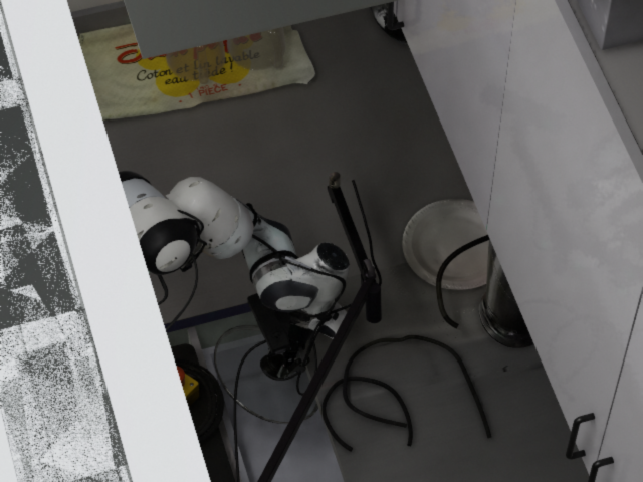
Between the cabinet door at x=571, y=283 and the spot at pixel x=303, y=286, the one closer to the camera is the cabinet door at x=571, y=283.
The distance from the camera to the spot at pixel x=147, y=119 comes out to 411cm.
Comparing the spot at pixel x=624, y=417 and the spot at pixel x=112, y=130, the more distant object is the spot at pixel x=112, y=130.
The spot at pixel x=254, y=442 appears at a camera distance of 391cm.
